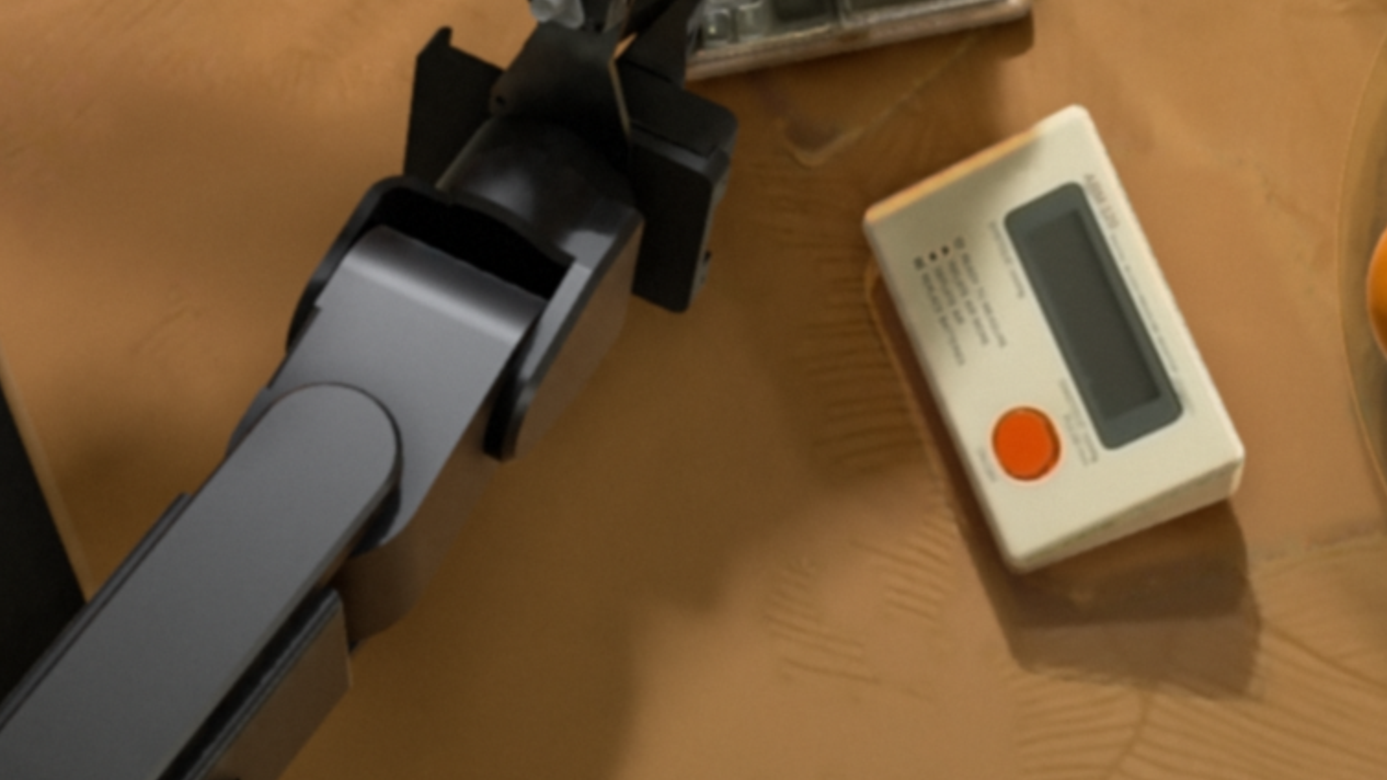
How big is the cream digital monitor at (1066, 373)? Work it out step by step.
True size ~ 12.8 cm
Edges: (973, 155), (1134, 531)
Size in pixels = sqrt((1134 - 973)**2 + (531 - 155)**2) = 409 px
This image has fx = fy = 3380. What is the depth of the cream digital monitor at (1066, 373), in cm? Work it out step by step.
Distance = focal length * true size / size in pixels = 3380 * 12.8 / 409 = 105.8 cm
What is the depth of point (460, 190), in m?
0.99
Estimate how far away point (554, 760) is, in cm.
105.9
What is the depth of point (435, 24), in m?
1.14
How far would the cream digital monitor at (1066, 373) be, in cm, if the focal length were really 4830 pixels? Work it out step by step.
Distance = focal length * true size / size in pixels = 4830 * 12.8 / 409 = 151.2 cm
